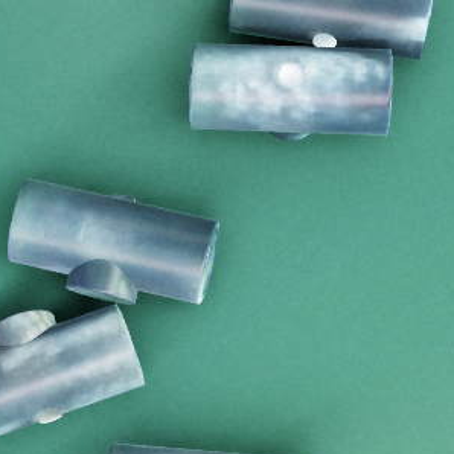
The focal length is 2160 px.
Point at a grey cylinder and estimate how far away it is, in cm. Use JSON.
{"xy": [89, 351], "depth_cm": 115.6}
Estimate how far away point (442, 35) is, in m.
1.231
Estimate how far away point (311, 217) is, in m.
1.213
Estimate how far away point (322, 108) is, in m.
1.175
